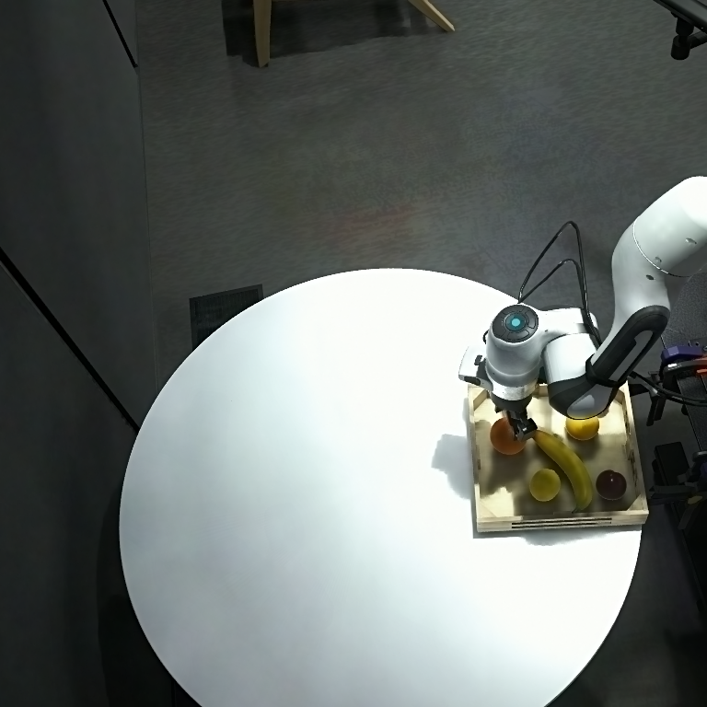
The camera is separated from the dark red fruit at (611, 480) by 173 centimetres.
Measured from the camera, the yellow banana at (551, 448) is 179 centimetres away.
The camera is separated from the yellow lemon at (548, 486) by 174 centimetres.
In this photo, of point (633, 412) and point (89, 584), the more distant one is point (633, 412).
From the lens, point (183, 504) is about 188 centimetres away.
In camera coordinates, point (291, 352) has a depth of 202 centimetres.
